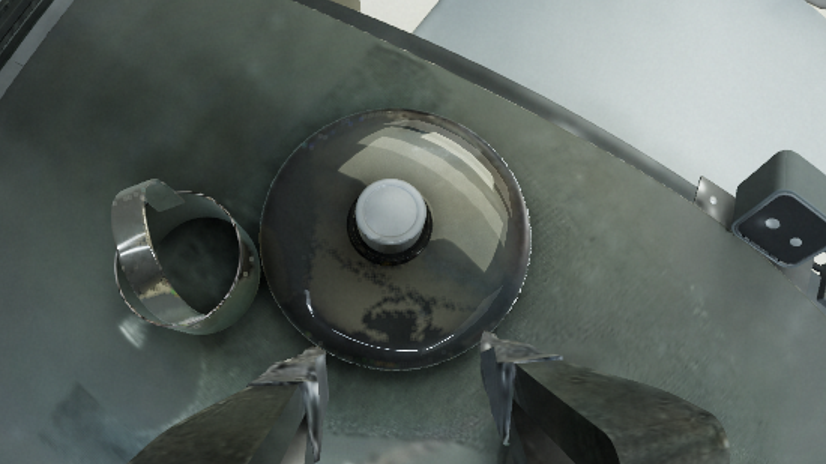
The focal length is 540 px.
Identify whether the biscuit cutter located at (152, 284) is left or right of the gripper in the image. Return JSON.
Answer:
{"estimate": "left"}
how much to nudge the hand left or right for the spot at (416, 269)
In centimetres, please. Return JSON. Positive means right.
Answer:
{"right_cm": 1.1}
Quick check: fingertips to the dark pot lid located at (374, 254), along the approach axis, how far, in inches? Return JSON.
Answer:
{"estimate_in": 2.6}
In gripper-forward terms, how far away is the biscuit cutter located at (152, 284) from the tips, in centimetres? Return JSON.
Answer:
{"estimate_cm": 2.1}
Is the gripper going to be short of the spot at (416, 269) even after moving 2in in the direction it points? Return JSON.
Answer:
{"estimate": true}
